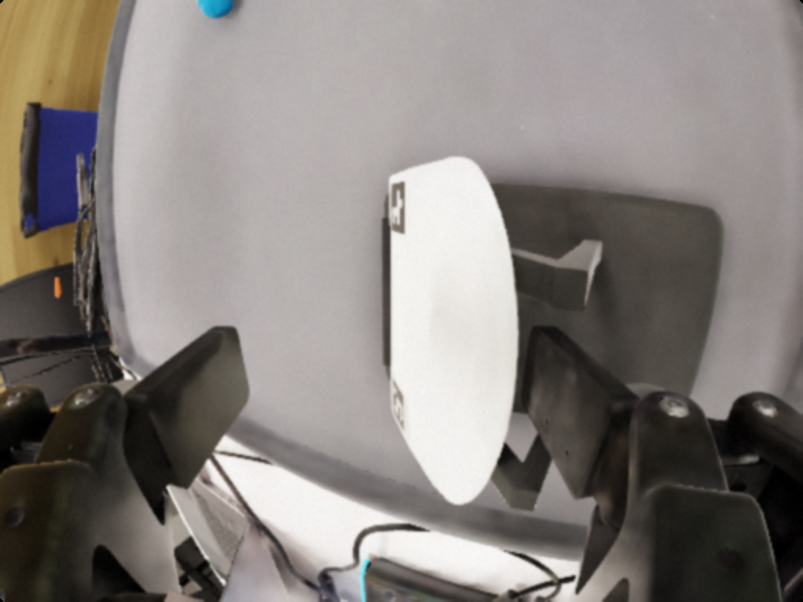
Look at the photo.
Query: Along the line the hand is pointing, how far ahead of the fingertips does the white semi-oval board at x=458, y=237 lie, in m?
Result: 0.008 m
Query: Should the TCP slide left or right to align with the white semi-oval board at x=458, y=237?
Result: right
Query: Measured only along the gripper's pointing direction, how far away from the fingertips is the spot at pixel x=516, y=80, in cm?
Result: 5.6 cm
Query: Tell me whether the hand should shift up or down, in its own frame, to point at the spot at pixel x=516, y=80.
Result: up
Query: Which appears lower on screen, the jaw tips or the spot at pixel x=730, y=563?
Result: the spot at pixel x=730, y=563
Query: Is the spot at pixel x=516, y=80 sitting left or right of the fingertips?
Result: right
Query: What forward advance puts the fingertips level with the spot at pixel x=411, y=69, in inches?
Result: 3.0 in
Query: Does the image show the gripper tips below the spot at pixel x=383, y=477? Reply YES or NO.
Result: NO
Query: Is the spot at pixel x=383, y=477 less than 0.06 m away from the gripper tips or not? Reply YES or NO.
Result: NO
